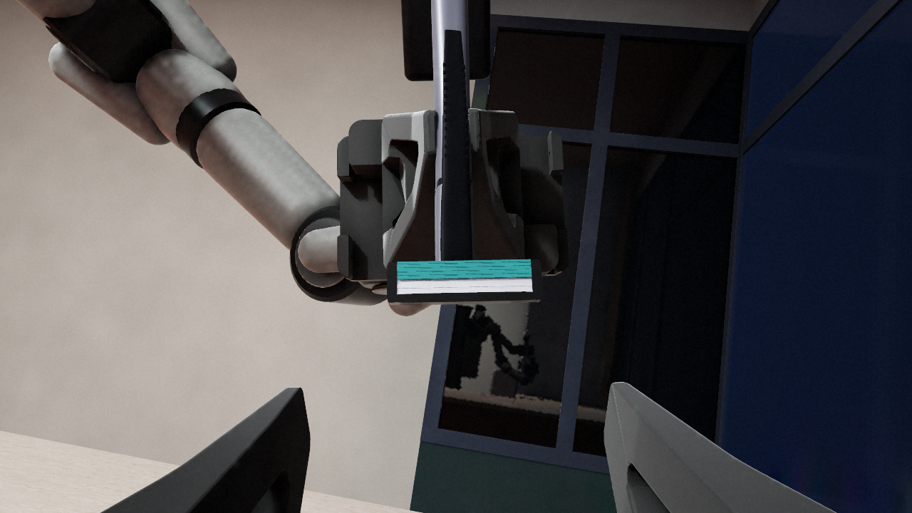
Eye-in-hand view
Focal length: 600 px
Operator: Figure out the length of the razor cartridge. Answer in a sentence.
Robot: The length of the razor cartridge is about 1.6 inches.
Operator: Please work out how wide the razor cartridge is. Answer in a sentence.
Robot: The breadth of the razor cartridge is about 0.4 inches.
